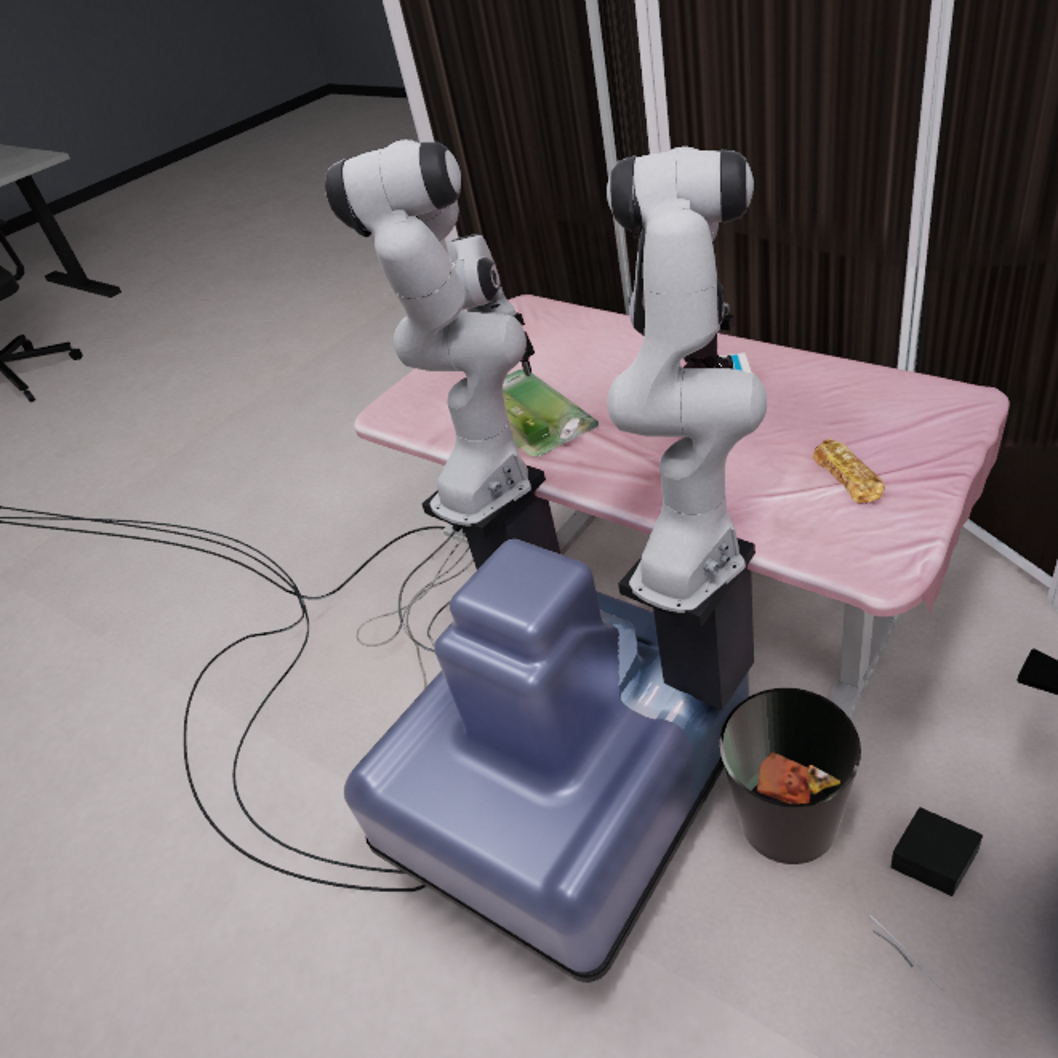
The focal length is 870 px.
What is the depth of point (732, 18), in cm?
203.5
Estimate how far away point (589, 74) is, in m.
2.549
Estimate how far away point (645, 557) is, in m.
1.535
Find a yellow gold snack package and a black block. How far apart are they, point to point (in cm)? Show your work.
Yellow gold snack package: pixel (866, 485), depth ≈ 170.1 cm
Black block: pixel (945, 865), depth ≈ 180.3 cm
Difference in the image plane ≈ 80.5 cm
Depth difference = 180.3 - 170.1 = 10.2 cm
Total distance = sqrt(difference in the image plane^2 + depth difference^2) = sqrt(80.5^2 + 10.2^2) = 81.1 cm
